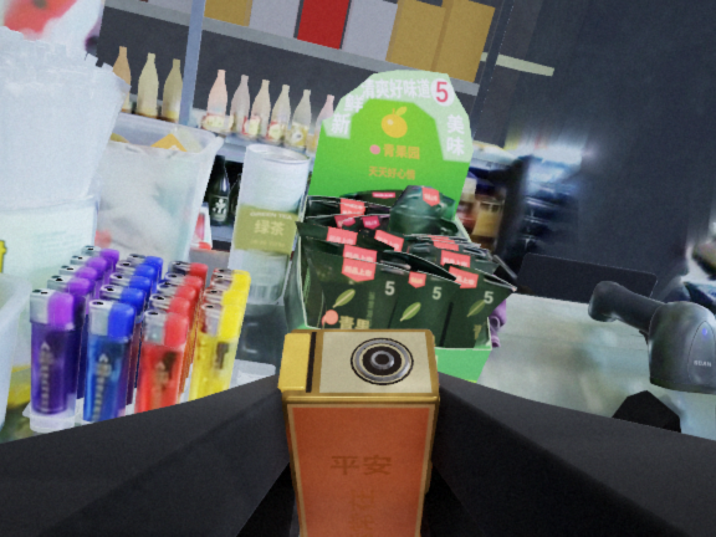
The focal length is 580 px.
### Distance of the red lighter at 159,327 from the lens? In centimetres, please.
29.5

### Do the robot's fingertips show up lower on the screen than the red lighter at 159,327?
yes

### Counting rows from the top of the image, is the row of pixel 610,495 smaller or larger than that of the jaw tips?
larger

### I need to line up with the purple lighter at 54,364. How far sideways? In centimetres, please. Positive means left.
+15.6

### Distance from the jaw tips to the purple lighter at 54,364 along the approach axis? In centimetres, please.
19.1

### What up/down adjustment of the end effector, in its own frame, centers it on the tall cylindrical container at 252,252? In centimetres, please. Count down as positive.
+8.1

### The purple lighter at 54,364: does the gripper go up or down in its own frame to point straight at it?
down

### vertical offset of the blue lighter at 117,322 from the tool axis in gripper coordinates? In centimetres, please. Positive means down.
+6.3

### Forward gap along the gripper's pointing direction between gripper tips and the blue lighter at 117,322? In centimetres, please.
19.3

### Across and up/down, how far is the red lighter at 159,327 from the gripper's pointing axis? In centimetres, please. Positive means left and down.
(+10.1, +6.7)

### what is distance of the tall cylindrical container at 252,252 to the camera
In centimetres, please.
48.9

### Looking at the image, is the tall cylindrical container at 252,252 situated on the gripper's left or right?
left

